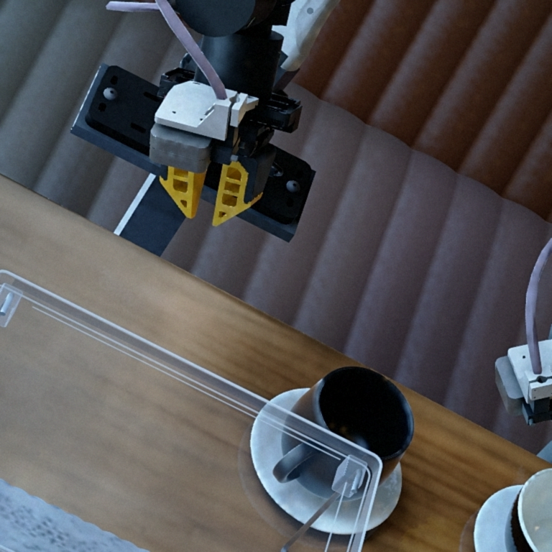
1. Depth ordering question: the spot at (78, 278) in front of the spot at (486, 311) relative to the camera? Answer yes or no.
Yes.
2. the spot at (216, 299) vs the spot at (367, 325), which is further away
spot at (367, 325)
3. Say how far the spot at (486, 311) is from the spot at (504, 302). Answer in feet. Leave out the unit.
0.1
